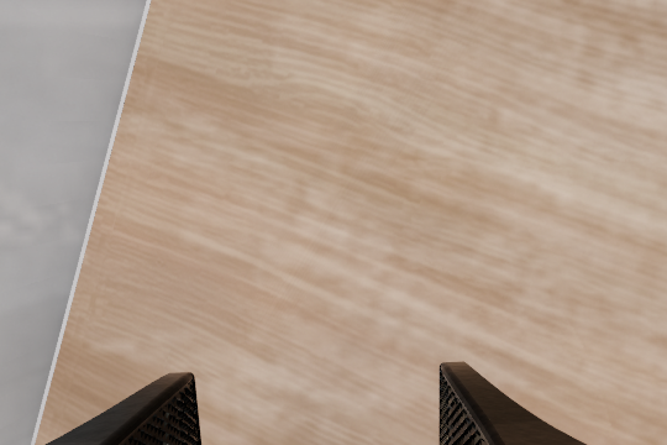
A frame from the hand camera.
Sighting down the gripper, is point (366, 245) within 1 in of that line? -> Yes
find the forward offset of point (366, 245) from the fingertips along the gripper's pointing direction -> Approximately 0.123 m
